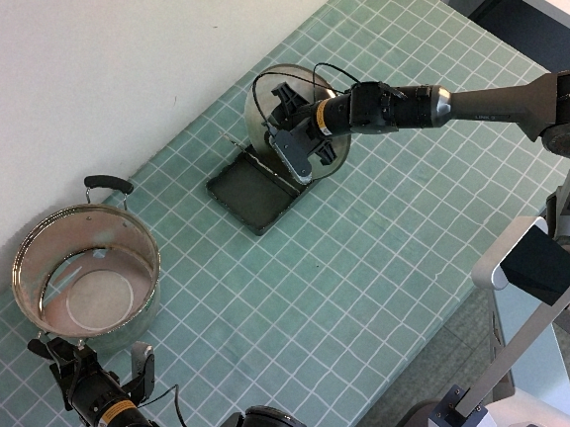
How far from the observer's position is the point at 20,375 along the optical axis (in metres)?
1.232

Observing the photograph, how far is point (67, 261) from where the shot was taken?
132.6 cm

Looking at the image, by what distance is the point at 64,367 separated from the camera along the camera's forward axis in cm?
102.5

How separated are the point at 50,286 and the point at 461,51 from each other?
3.001 ft

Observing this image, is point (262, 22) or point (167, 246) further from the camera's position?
point (262, 22)

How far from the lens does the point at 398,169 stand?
144.4cm

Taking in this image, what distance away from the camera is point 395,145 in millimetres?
1468

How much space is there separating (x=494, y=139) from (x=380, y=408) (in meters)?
0.823

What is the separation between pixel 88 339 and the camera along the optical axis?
1.149 meters

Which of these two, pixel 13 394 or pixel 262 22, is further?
pixel 262 22

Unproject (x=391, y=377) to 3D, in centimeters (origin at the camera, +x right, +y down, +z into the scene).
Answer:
(17.0, 26.2, 125.8)

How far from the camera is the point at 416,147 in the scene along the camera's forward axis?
4.816 ft

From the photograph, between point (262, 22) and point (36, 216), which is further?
point (262, 22)

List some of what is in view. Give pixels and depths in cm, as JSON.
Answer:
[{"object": "pot", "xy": [81, 309], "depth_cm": 128.6}]

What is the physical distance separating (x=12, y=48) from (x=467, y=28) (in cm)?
97.2

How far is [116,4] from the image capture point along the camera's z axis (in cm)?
109.0

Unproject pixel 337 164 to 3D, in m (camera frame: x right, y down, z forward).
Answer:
(0.090, -0.084, 1.340)

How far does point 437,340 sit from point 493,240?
2.485ft
